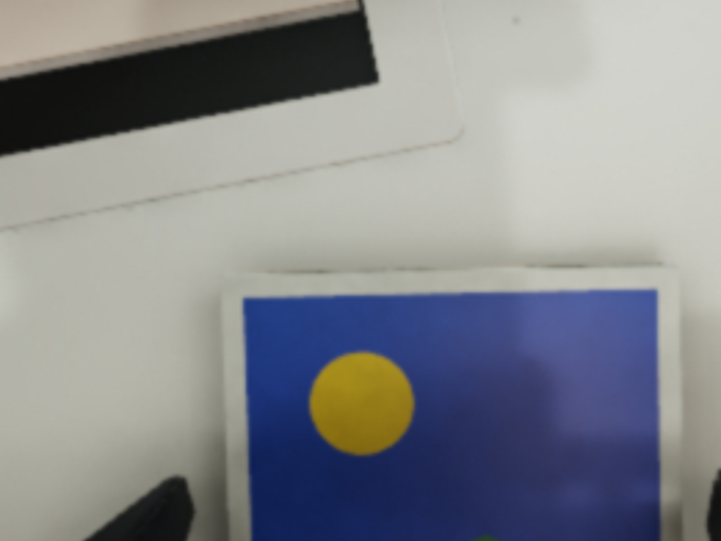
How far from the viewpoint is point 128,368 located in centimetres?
13.0

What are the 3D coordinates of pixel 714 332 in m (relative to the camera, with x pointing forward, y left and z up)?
(0.104, -0.068, -0.012)

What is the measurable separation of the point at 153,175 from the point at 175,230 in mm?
11

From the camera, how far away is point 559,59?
10.7 cm

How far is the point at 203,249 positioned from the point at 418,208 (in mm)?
42

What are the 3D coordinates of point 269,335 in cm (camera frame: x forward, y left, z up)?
(11.2, 1.3, -1.1)

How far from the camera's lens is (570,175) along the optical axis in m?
0.108

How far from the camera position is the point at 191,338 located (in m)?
0.127

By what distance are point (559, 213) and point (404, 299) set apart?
3.3 centimetres

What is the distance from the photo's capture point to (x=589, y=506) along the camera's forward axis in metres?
0.101

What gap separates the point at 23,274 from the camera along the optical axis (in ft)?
0.439

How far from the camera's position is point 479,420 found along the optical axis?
0.105 metres

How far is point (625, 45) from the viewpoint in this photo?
0.342 feet

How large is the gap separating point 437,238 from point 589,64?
44 millimetres
